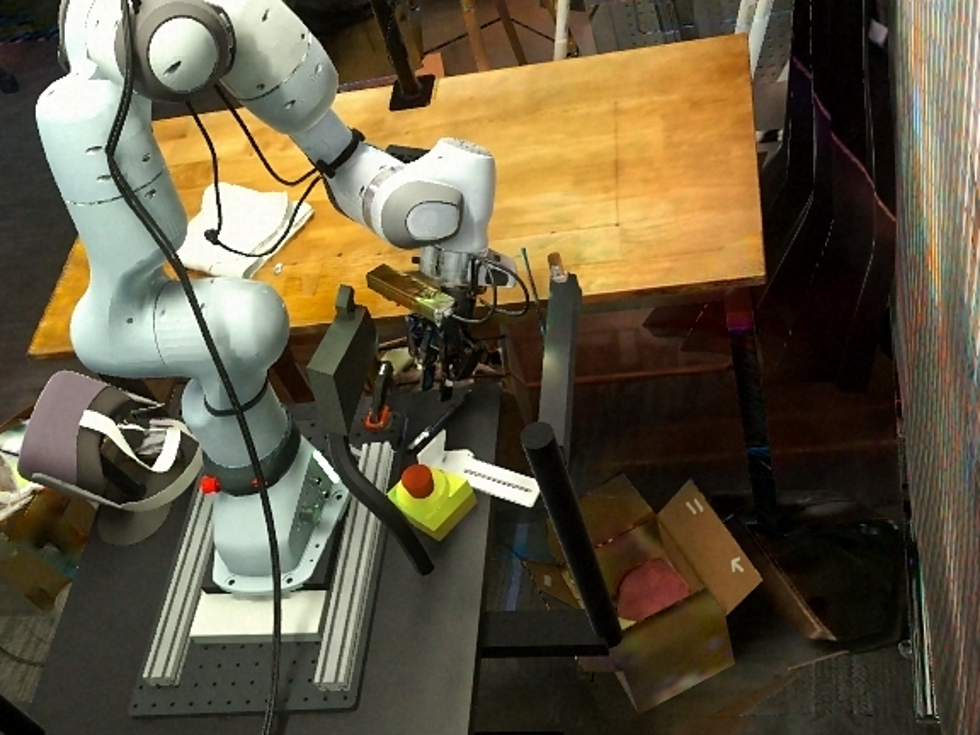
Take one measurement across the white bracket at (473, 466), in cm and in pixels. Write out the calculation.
Actual size ≈ 17.2 cm
Edges: (427, 445), (537, 495)
Size in the image = √((537 − 427)² + (495 − 445)²) = 121 px
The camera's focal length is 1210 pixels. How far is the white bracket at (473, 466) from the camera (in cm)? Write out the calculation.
Distance = focal length × actual size ÷ size in the image = 1210 × 17.2 ÷ 121 = 172.0 cm
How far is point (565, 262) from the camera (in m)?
1.847
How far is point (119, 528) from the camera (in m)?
1.728
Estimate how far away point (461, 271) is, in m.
1.574
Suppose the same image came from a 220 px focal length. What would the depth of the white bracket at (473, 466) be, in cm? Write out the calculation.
Distance = focal length × actual size ÷ size in the image = 220 × 17.2 ÷ 121 = 31.3 cm
